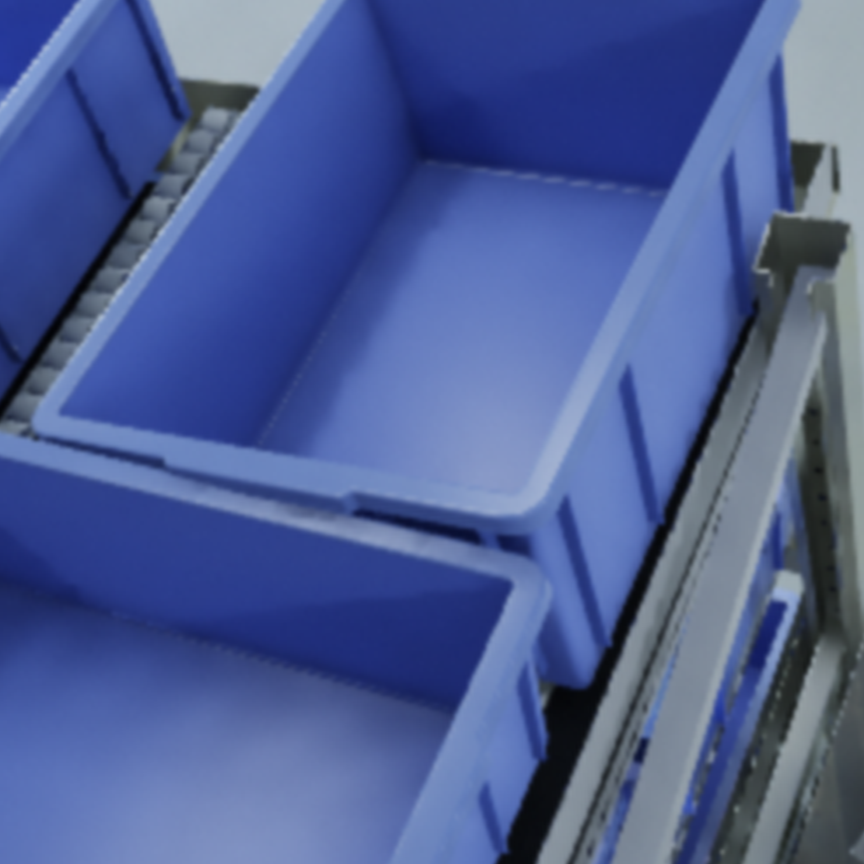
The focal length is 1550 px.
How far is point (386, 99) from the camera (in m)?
1.236
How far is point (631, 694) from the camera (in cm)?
102.3
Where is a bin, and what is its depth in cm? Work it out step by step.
Location: (529, 341)
Edges: (238, 121), (727, 356)
Apparent size = √((727 − 238)² + (356 − 121)²) = 543 px
True size ≈ 38.3 cm
Depth = focal length × true size ÷ apparent size = 1550 × 38.3 ÷ 543 = 109.3 cm
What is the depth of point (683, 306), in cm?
100.3
